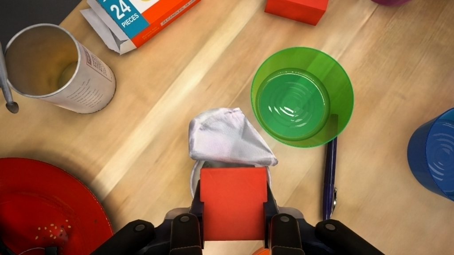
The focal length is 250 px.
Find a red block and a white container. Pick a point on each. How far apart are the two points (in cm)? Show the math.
Red block: at (233, 187), depth ~ 13.3 cm
White container: at (62, 80), depth ~ 33.3 cm
Gap in the image plane ~ 23.8 cm
Depth gap = 33.3 - 13.3 = 20.0 cm
Distance = sqrt(gap in the image plane**2 + depth gap**2) = sqrt(23.8**2 + 20.0**2) = 31.1 cm
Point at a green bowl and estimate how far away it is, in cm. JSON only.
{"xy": [282, 99], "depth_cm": 33.5}
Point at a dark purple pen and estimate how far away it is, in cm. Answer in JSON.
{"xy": [330, 144], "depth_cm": 32.3}
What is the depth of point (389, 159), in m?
0.332
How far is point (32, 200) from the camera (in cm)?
31.1
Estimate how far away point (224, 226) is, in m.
0.130
